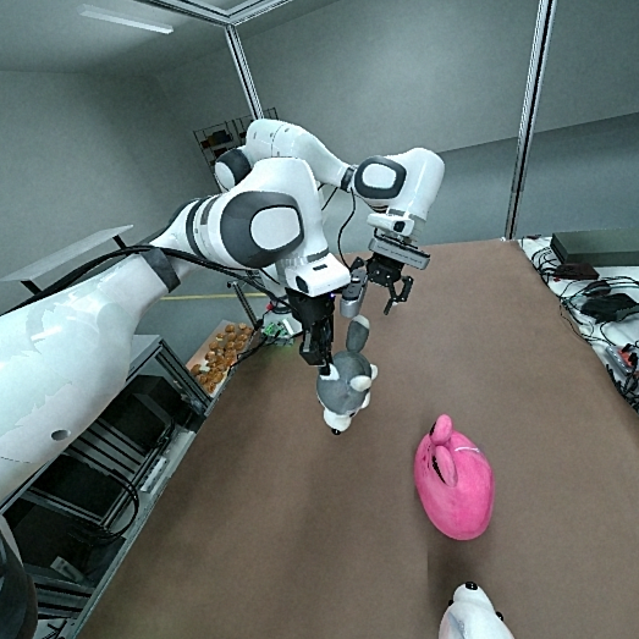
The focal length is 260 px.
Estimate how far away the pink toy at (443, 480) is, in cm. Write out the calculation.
Physical size ≈ 15.4 cm
Endpoints: (417, 489), (489, 465)
Size in the image = √((489 − 417)² + (489 − 465)²) = 76 px
Depth = focal length × physical size / size in the image = 260 × 15.4 / 76 = 52.7 cm
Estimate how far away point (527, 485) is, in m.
0.57
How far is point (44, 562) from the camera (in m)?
1.05
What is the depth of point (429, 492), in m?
0.53
